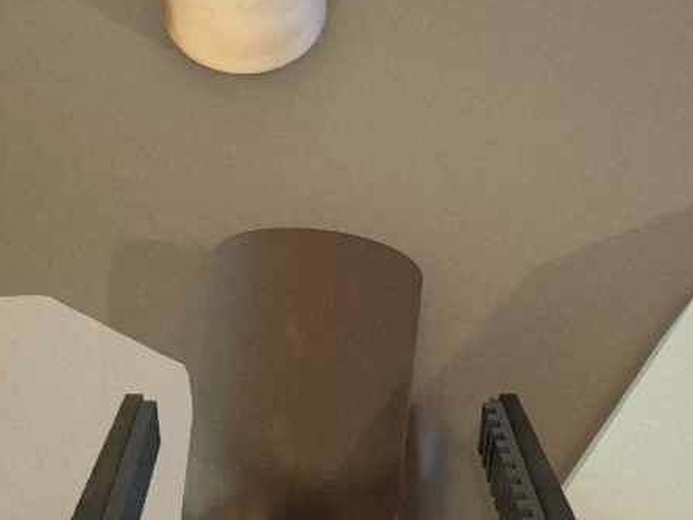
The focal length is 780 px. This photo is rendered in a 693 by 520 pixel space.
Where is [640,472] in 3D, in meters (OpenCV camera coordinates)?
(0.063, 0.045, 0.169)

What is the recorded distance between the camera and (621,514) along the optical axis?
6.47 inches

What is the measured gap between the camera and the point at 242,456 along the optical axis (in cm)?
16.6

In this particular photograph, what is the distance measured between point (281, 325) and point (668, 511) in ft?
0.292

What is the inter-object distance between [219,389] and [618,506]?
3.51 inches

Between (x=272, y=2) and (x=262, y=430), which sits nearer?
(x=262, y=430)

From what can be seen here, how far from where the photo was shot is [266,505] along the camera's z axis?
16.1 centimetres

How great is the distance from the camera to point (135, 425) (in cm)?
15.0

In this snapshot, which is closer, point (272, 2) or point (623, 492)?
point (623, 492)

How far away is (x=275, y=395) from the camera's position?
168mm

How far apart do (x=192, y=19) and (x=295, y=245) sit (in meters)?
0.106

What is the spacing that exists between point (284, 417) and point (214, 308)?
1.37 inches

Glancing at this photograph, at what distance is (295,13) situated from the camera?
0.814 feet

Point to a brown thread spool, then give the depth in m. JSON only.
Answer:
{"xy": [302, 503], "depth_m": 0.161}

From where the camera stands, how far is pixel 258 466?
16.4cm

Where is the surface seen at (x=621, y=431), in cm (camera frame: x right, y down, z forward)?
(6.1, 3.8, 17.6)

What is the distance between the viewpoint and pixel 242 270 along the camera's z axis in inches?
7.16
